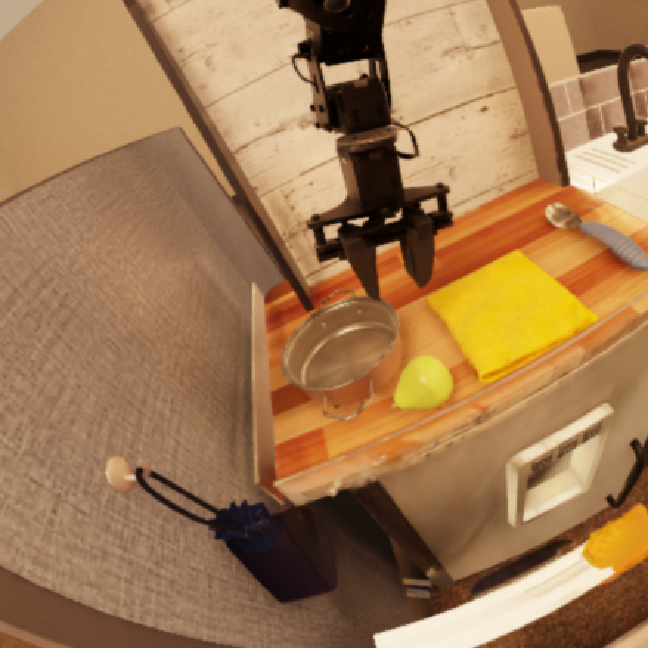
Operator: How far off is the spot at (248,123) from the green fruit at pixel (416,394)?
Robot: 11.1 in.
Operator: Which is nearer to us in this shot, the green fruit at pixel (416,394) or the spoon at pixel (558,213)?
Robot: The green fruit.
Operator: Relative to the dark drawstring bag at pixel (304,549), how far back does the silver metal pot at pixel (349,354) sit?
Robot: 4.4 in.
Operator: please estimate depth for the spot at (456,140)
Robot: 14.3 in.
